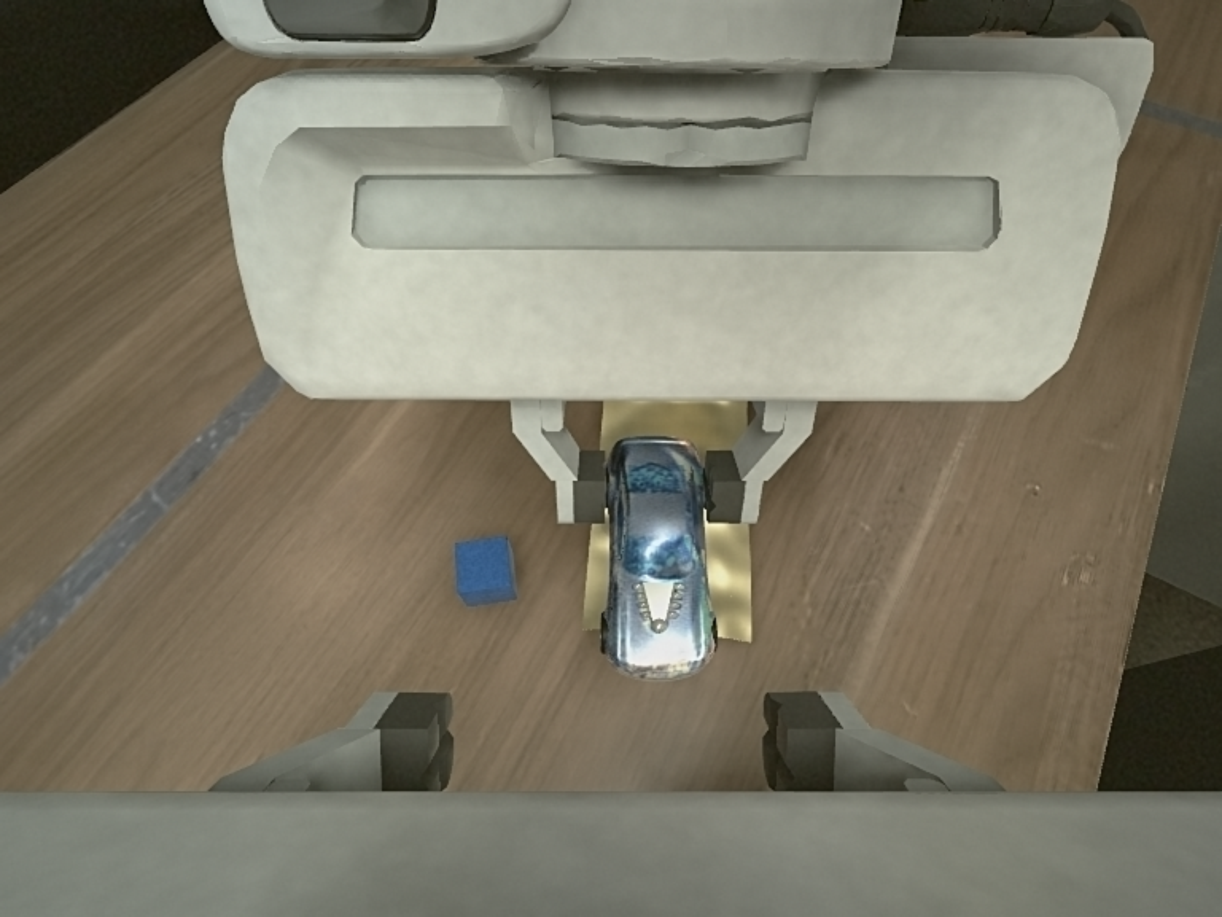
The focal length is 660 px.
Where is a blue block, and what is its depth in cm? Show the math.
Position in the image: (492, 585)
Edge pixels: (482, 539), (488, 604)
Span in pixels = sqrt((488 - 482)^2 + (604 - 539)^2) = 65 px
Physical span: about 3.3 cm
Depth = focal length * physical span / span in pixels = 660 * 3.3 / 65 = 33.5 cm
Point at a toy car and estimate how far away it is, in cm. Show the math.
Position in the image: (643, 522)
Edge pixels: (658, 436), (658, 680)
Span in pixels = 680 - 436 = 244 px
Physical span: about 7.5 cm
Depth = focal length * physical span / span in pixels = 660 * 7.5 / 244 = 20.3 cm
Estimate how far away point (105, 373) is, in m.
0.39
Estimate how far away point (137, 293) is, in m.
0.42
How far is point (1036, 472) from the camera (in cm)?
36.2
